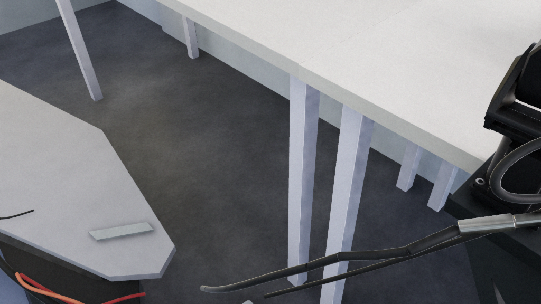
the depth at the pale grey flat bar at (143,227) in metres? 0.816 meters
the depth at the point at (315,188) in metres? 1.447 meters
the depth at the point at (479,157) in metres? 0.460 meters
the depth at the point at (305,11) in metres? 0.739 meters
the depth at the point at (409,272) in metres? 1.199 meters
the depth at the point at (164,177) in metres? 1.502 meters
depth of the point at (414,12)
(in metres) 0.730 meters
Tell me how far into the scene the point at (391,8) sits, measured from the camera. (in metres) 0.743 meters
